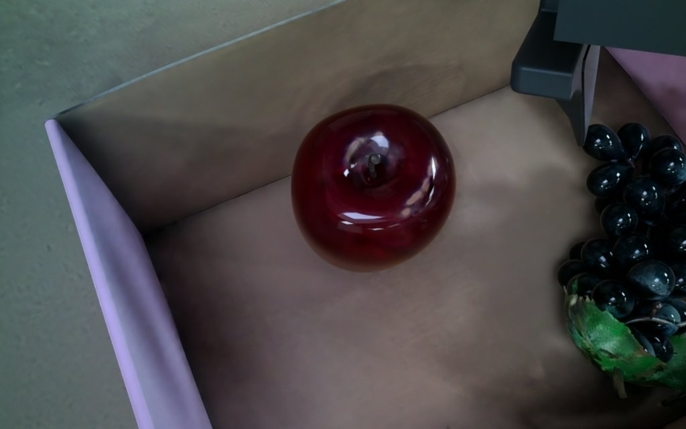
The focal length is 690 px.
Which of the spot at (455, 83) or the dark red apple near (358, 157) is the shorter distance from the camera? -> dark red apple near (358, 157)
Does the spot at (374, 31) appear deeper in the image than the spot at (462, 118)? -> No.
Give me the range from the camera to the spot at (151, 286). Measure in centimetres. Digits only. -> 32.7
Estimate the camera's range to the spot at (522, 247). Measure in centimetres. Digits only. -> 36.7
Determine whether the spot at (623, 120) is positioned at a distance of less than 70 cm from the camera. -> Yes.
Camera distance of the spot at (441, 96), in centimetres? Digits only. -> 39.0
